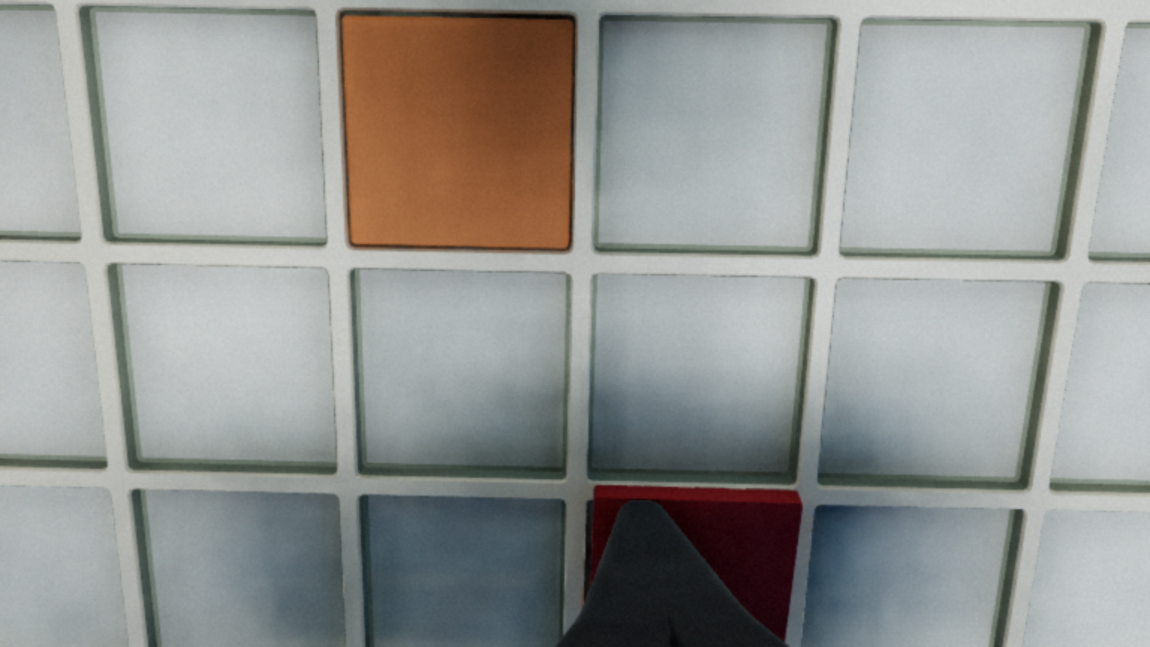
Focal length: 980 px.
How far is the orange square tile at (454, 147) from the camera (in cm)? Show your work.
Real size ≈ 2.6 cm
Edge pixels: (453, 245), (457, 18)
Apparent size = sqrt((457 - 453)^2 + (245 - 18)^2) = 227 px
Distance = focal length * real size / apparent size = 980 * 2.6 / 227 = 11.2 cm
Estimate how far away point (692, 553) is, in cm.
10.1
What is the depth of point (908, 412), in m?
0.123
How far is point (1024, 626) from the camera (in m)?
0.128
